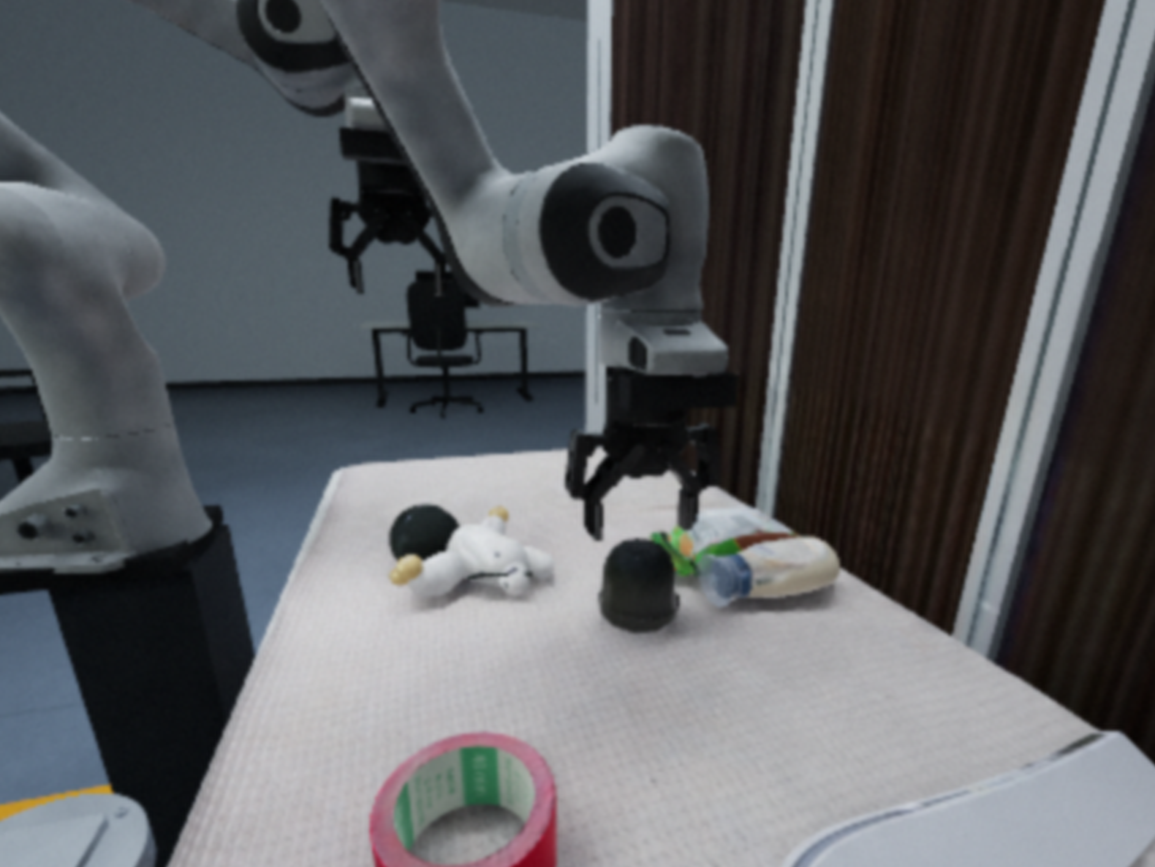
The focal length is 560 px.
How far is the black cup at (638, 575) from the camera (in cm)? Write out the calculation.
Physical size ≈ 7.8 cm
Endpoints: (638, 538), (638, 618)
Size in the image = 618 - 538 = 80 px
Depth = focal length * physical size / size in the image = 560 * 7.8 / 80 = 54.6 cm
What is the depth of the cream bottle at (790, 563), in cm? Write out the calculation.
Physical size ≈ 6.1 cm
Endpoints: (786, 538), (795, 594)
Size in the image = sqrt((795 - 786)^2 + (594 - 538)^2) = 57 px
Depth = focal length * physical size / size in the image = 560 * 6.1 / 57 = 59.9 cm
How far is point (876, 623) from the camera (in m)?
0.563
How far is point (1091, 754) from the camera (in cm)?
36.0
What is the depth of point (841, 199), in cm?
97.8
